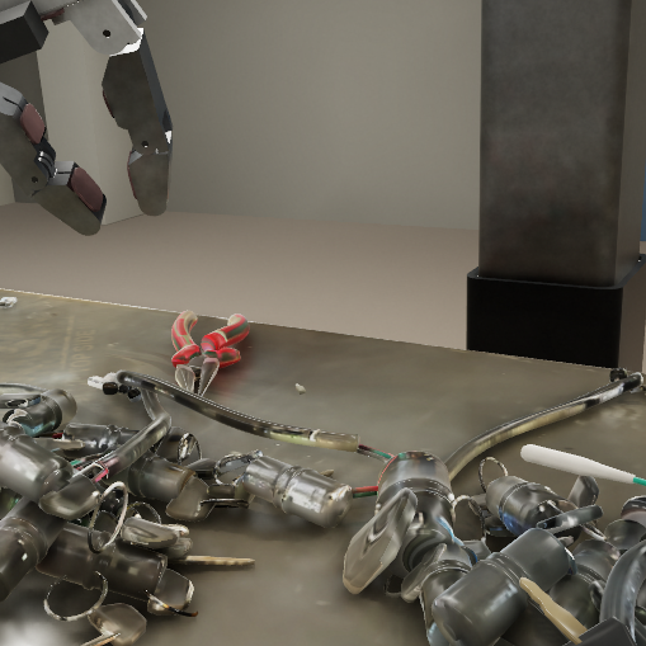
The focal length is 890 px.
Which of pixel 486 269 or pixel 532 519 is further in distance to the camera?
pixel 486 269

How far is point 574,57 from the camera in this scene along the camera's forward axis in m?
0.76

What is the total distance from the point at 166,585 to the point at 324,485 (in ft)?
0.30

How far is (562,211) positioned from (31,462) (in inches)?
22.62

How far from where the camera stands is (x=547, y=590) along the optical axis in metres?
0.33

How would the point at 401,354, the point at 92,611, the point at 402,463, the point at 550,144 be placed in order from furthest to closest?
the point at 550,144 → the point at 401,354 → the point at 402,463 → the point at 92,611

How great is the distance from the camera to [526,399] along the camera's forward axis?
0.57 metres

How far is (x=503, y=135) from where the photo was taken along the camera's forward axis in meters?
0.81

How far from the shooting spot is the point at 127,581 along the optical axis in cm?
36.4

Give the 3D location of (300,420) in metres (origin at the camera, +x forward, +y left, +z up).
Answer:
(0.553, 0.014, -0.061)

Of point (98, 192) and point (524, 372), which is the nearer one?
point (524, 372)

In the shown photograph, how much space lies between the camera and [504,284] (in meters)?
0.84

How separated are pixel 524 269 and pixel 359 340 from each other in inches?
8.65

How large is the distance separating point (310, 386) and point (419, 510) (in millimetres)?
228

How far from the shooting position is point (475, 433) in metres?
0.53

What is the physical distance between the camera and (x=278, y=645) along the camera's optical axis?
0.35 metres

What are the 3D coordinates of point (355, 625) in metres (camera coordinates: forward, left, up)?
(0.358, -0.013, -0.121)
